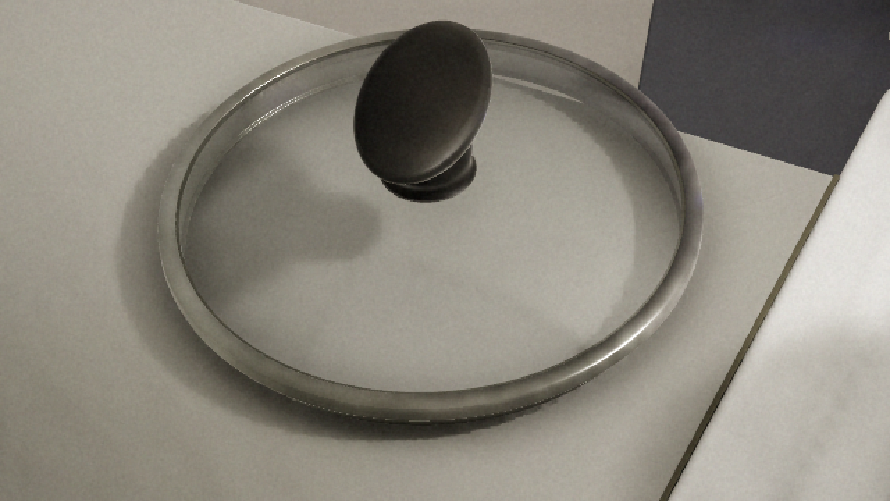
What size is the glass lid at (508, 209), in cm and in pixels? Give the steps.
Actual size ≈ 15.4 cm
Edges: (167, 282), (696, 170)
Size in pixels = √((696 - 167)² + (282 - 170)²) = 541 px
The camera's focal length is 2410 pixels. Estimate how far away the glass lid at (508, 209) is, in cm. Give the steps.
Distance from the camera = focal length · actual size / size in pixels = 2410 · 15.4 / 541 = 68.6 cm
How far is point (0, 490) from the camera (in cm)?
63.5
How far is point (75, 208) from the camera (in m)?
0.709
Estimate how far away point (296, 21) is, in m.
0.765
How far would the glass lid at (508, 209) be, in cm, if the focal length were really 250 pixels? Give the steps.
Distance from the camera = focal length · actual size / size in pixels = 250 · 15.4 / 541 = 7.1 cm
